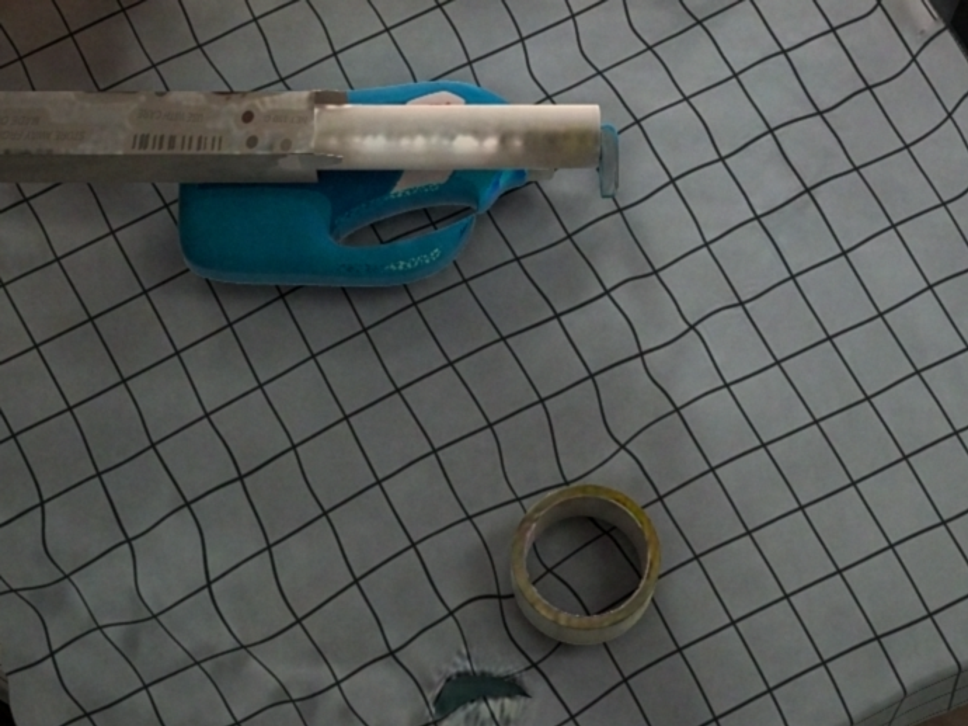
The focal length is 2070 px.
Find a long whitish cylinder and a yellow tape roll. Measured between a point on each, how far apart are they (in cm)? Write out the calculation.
Long whitish cylinder: pixel (490, 134), depth ~ 127.3 cm
Yellow tape roll: pixel (578, 628), depth ~ 123.3 cm
Gap across the image ~ 30.5 cm
Depth gap = 127.3 - 123.3 = 4.0 cm
Total distance = sqrt(gap across the image**2 + depth gap**2) = sqrt(30.5**2 + 4.0**2) = 30.8 cm
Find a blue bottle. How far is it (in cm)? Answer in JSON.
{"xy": [212, 242], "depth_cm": 129.2}
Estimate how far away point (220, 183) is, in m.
1.299
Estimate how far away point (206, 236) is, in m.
1.292
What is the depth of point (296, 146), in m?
1.262
